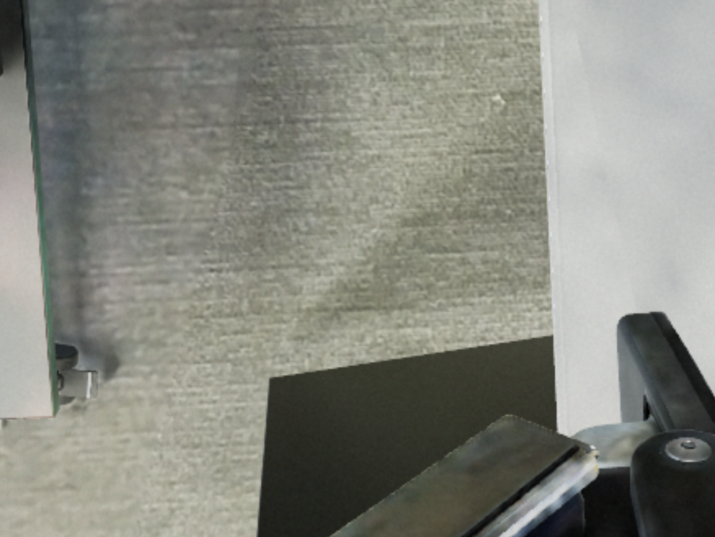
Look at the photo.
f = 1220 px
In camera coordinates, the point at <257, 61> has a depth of 103 centimetres.
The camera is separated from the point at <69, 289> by 107 centimetres.
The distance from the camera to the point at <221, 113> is 104 centimetres.
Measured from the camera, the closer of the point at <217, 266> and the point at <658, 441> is the point at <658, 441>.
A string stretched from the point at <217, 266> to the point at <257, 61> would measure 18 centimetres.
